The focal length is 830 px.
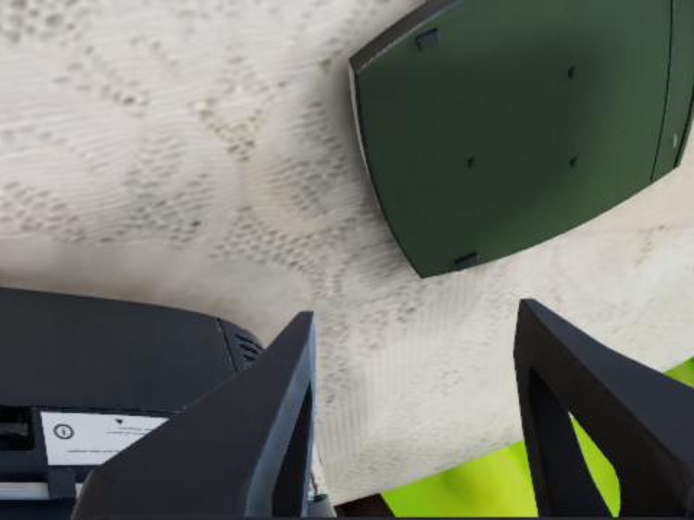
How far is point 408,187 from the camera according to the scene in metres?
0.323

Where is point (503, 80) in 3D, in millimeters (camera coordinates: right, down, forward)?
(56, -64, 296)

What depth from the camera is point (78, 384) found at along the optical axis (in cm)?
27.8

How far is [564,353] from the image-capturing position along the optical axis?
5.15 inches

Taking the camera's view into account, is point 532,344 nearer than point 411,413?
Yes

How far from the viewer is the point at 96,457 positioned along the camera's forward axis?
26.0 cm

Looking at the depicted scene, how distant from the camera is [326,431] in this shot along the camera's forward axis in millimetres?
465

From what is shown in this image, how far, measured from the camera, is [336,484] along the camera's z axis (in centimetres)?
52.2

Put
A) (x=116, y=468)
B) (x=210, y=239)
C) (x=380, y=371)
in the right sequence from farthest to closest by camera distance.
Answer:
(x=380, y=371) > (x=210, y=239) > (x=116, y=468)

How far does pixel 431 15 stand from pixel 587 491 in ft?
0.560

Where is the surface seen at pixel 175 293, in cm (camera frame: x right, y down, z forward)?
(-7.0, 1.4, 34.2)

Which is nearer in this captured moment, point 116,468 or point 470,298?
point 116,468

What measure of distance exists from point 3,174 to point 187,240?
7.3 centimetres

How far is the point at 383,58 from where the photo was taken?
0.271m

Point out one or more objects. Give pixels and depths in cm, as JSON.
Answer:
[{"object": "black battery cover", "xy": [33, 358], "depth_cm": 27.6}, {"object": "dark flat panel", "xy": [446, 120], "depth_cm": 30.2}]

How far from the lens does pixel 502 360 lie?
0.472m

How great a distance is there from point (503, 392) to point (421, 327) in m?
0.109

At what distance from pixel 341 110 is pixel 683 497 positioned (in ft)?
0.741
